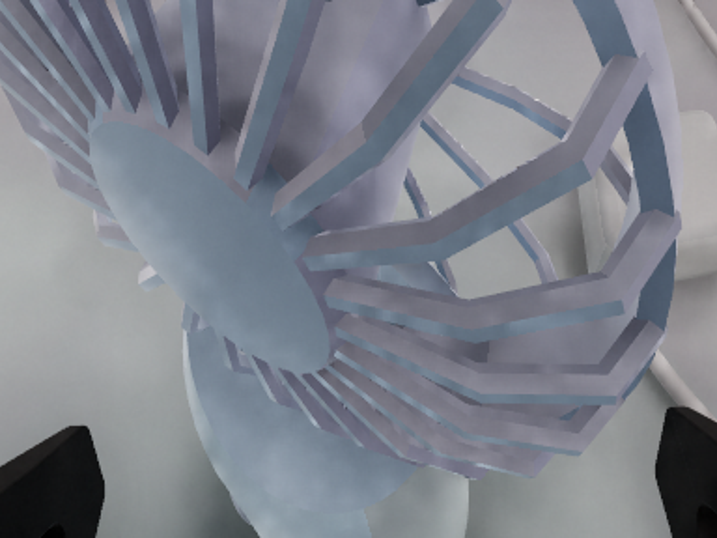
[request] Tell which is farther away: the small blue fan at (239, 113) or point (708, 529). Tell me briefly.
[reply] The more distant is point (708, 529).
[request] Find the distance between point (30, 533) and the camera. I need it in mm. Tell me briefly.
[reply] Approximately 94 millimetres.
[request] depth check: point (299, 525) vs point (112, 152), which is farther
Tell me briefly.
[reply] I'd go with point (299, 525).
[request] How far do you reckon point (295, 331) is from point (112, 152)? I need it in mm. Tell me briefly.
[reply] Estimated: 18 millimetres.
